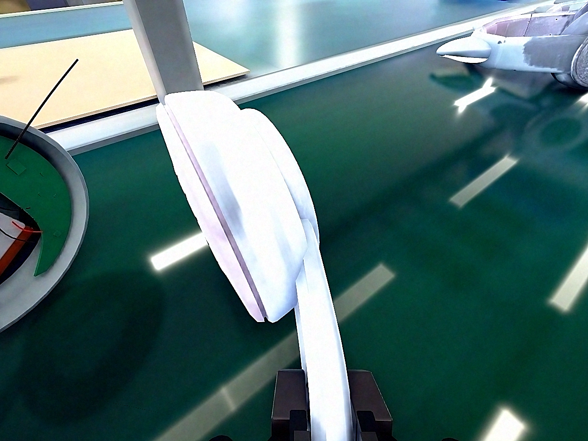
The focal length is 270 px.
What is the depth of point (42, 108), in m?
0.272
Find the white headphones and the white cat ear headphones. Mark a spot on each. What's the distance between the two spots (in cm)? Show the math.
White headphones: at (226, 187), depth ≈ 7.0 cm
White cat ear headphones: at (525, 35), depth ≈ 42.1 cm
Offset across the image ≈ 46.6 cm
Depth offset = 42.1 - 7.0 = 35.1 cm
Straight-line distance = √(offset across the image² + depth offset²) = √(46.6² + 35.1²) = 58.3 cm
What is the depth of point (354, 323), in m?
0.137
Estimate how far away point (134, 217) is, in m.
0.186
